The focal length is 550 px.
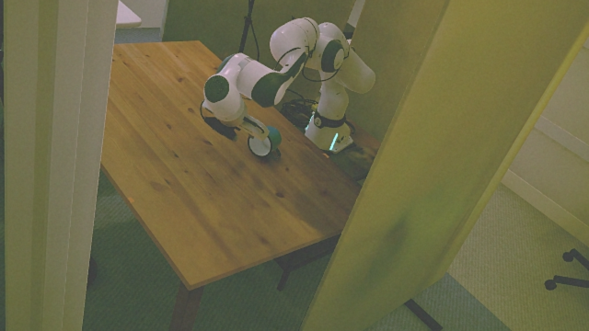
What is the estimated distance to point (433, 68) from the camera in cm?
128.7

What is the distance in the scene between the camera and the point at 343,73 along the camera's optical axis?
199.6 cm

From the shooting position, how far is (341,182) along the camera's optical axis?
180.8 centimetres

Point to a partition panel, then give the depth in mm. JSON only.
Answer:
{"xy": [494, 99], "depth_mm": 1691}

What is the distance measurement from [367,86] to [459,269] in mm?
1282

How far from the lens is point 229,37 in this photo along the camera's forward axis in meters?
2.729

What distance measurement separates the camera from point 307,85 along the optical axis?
2818mm

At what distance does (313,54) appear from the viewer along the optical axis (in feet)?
5.738

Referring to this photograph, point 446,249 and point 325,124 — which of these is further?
point 446,249

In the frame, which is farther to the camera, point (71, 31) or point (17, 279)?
point (17, 279)

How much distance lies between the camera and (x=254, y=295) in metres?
2.294

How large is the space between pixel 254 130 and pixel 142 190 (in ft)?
1.149

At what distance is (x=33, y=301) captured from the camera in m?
0.907

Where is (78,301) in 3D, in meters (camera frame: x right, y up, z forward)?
(-0.384, -0.241, 0.979)

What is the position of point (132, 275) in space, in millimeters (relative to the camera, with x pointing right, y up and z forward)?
(-649, -439, 2197)

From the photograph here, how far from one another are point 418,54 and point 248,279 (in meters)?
1.210

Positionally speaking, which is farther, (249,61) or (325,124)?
(325,124)

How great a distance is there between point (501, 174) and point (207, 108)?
132.6cm
